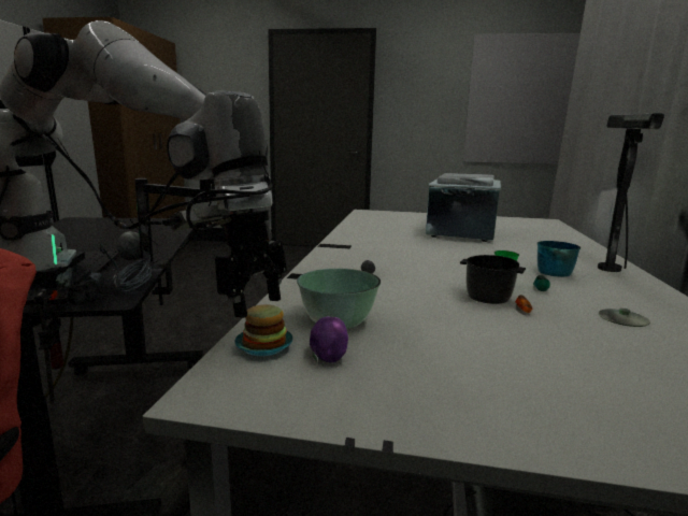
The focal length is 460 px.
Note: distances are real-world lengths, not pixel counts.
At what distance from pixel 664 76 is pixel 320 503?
1781 mm

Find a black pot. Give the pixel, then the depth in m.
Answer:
(483,272), 0.997 m

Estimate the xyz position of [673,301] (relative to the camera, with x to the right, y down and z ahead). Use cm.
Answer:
(76.1, 10.0, 106.5)

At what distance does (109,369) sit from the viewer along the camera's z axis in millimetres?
2250

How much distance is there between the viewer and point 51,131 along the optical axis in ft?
3.596

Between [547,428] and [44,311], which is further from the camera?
[44,311]

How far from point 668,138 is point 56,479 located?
6.740 feet

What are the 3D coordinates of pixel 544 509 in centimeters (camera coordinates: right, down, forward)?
(64.2, 80.4, 146.9)

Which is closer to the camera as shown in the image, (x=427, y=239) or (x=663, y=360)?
(x=663, y=360)

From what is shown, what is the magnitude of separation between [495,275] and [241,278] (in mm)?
561

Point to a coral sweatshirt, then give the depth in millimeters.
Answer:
(12, 302), 711 millimeters

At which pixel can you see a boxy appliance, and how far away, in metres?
(470, 212), 1.616 metres

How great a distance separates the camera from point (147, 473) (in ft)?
5.136

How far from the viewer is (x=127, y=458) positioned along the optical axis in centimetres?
163.5

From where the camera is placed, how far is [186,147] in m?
0.701

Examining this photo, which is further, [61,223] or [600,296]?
[61,223]

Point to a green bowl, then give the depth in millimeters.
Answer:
(340, 297), 809 millimeters

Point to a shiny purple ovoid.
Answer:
(333, 338)

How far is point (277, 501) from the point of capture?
1464 millimetres

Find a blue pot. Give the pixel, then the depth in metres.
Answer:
(557, 252), 1.212 metres

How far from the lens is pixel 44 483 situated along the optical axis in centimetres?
121.1

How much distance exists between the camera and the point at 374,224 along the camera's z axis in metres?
1.933

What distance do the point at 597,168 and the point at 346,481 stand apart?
1.595 m
